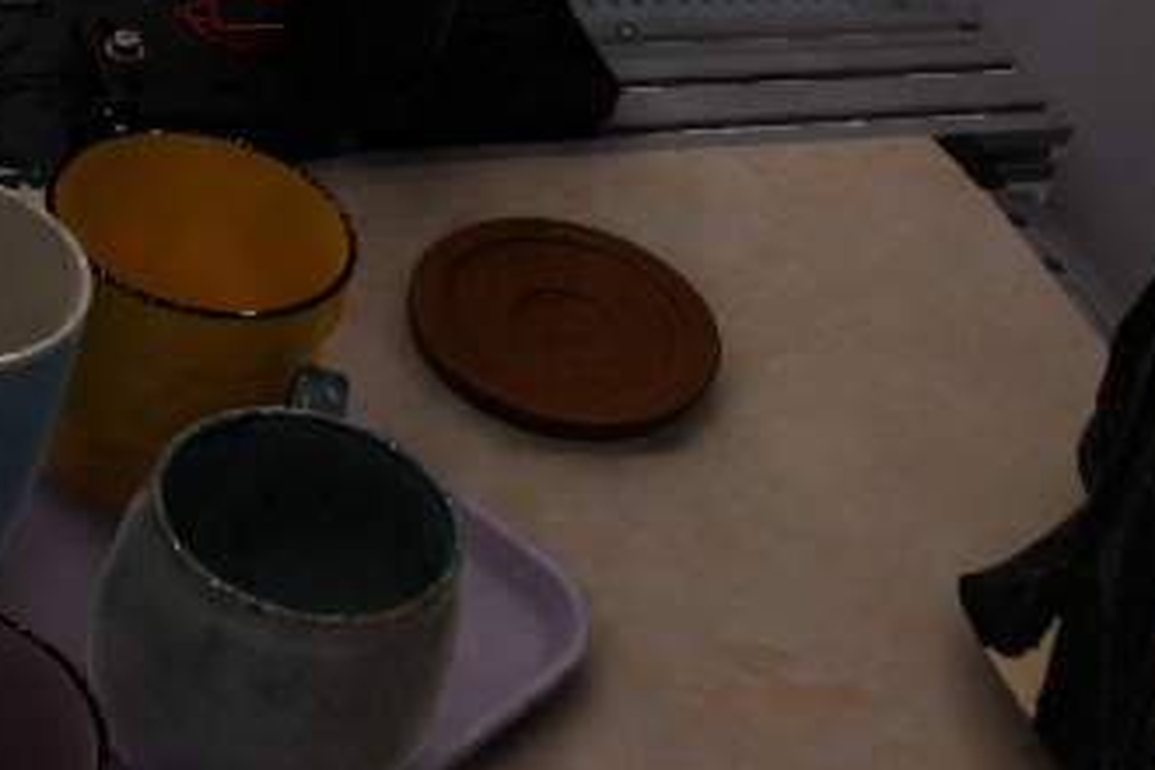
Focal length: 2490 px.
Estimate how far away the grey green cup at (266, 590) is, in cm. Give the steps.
Actual size ≈ 9.0 cm
Opposite edges: (116, 540), (454, 653)
Size in the image = √((454 - 116)² + (653 - 540)²) = 356 px
Depth = focal length · actual size / size in the image = 2490 · 9.0 / 356 = 62.9 cm
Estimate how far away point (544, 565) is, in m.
0.762
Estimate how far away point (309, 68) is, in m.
0.900
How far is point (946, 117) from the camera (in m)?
1.055
